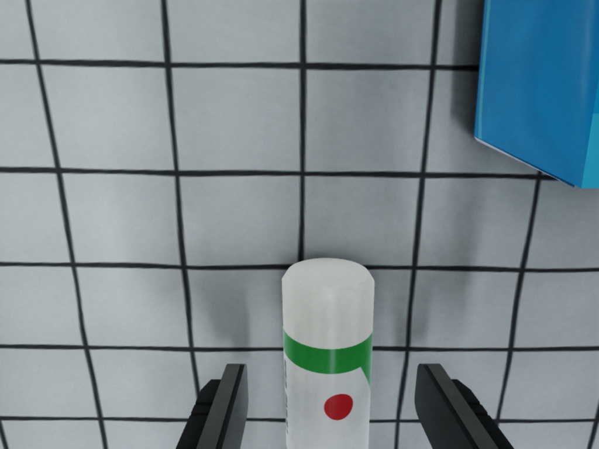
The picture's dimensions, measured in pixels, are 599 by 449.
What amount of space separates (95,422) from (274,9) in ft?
0.629

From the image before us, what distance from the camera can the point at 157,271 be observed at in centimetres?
12.7

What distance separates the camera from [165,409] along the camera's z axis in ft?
0.464

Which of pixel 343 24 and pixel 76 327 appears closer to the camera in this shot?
pixel 343 24

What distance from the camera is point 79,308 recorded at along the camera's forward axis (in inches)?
5.13

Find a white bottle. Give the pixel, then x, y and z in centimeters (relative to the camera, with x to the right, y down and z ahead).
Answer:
(341, 390), at (1.4, 5.5, 10.1)

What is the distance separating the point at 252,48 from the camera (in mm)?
109

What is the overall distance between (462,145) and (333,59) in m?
0.058

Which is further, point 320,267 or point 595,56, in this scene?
point 320,267

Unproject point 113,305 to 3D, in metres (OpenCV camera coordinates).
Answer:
(-0.079, 0.034, 0.130)

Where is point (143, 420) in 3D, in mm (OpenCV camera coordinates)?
(-73, 91, 143)

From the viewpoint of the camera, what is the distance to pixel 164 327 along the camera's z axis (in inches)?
5.21

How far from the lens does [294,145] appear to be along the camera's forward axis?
116 millimetres

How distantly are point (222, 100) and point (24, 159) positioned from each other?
7.9 cm

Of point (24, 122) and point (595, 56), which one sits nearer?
point (595, 56)

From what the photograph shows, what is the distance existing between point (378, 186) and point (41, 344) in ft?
0.522

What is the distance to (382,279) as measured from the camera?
0.128 meters

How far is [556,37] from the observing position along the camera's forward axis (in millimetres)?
75
